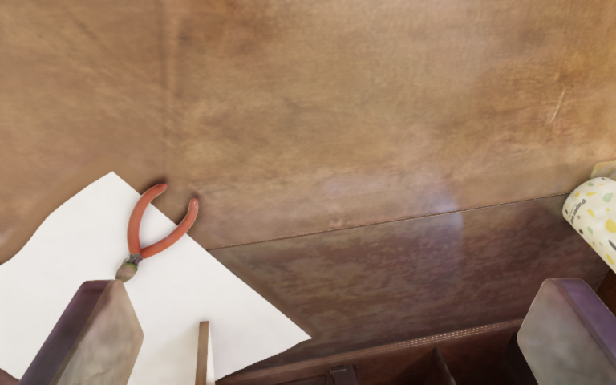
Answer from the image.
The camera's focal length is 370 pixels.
(1) Give me the depth of pixel column 607, row 58.
Solution: 13.0 inches.
(2) What's the depth of pixel column 432, row 257 in this frame?
Solution: 16.9 inches.
(3) Relative to pixel column 110, row 292, how far back does pixel column 553, row 70 sit?
Solution: 10.1 inches.
(4) If you measured straight from pixel column 112, row 141 to pixel column 607, row 58 with a ruler, what would you get?
Solution: 16.8 inches.
